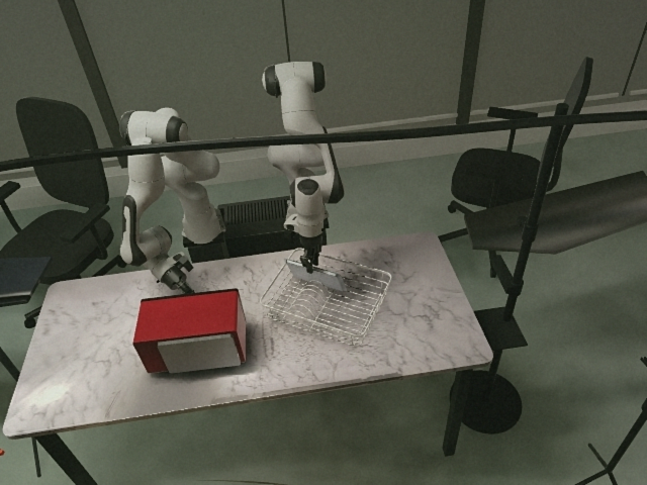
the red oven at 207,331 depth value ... 1.7 meters
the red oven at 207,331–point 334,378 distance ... 0.4 meters
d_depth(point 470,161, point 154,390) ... 1.3 meters
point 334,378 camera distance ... 1.7 meters
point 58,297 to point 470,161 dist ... 2.2 meters
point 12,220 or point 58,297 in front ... point 58,297
